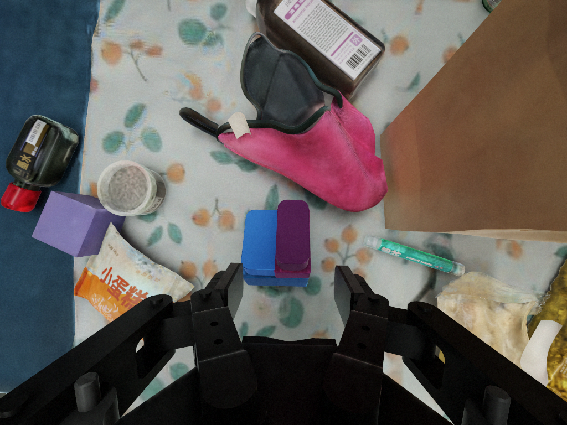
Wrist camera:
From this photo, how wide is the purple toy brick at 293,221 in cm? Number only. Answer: 2.8
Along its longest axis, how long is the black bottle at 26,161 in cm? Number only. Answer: 8.3
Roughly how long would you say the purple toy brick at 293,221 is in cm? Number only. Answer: 6.9
